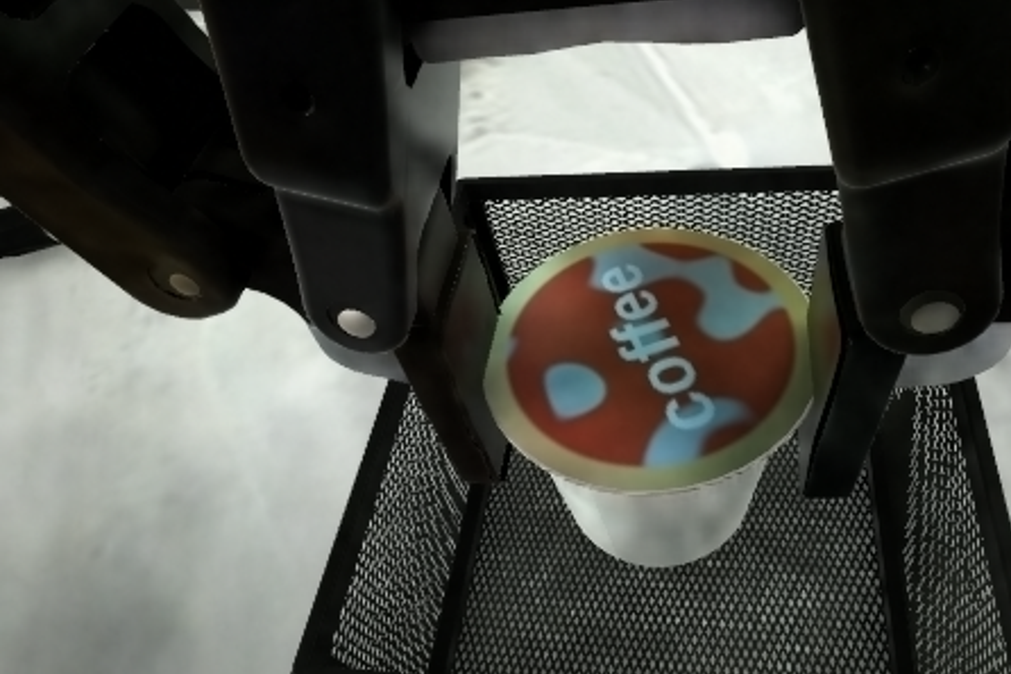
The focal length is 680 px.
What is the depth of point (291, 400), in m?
0.20
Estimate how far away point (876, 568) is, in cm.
15.0
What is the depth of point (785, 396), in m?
0.09
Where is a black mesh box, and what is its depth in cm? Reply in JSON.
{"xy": [885, 461], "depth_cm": 15.7}
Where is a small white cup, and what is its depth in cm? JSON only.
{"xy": [640, 409], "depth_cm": 9.5}
